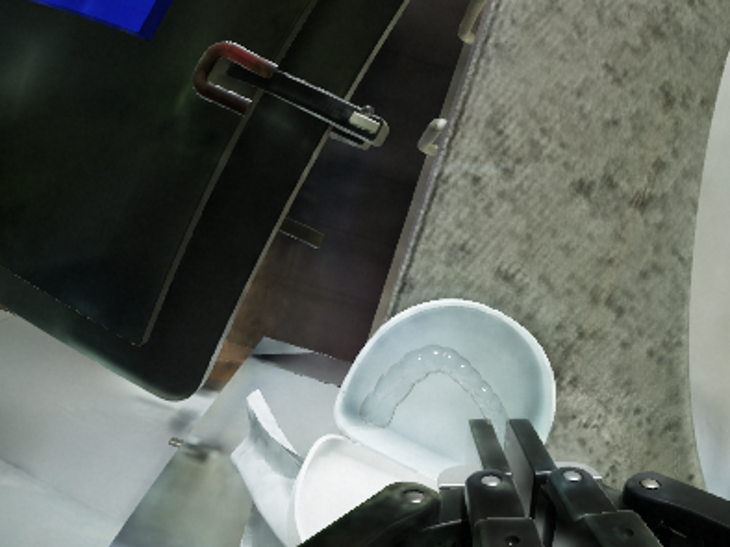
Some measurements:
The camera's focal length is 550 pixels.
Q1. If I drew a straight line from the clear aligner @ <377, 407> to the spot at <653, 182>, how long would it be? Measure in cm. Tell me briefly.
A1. Roughly 13.8 cm in a straight line.

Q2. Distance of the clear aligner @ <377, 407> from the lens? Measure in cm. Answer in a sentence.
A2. I'd estimate 15.4 cm.

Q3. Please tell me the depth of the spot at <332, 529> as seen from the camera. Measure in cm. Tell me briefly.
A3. Around 9.9 cm.

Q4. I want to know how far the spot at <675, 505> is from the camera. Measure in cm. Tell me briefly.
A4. 9.9 cm or so.

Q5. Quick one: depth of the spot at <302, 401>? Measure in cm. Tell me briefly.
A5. Around 86.5 cm.

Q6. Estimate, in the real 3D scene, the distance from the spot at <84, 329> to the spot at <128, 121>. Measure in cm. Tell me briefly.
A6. roughly 13.5 cm

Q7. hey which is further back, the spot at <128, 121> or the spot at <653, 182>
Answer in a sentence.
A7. It's the spot at <128, 121>.

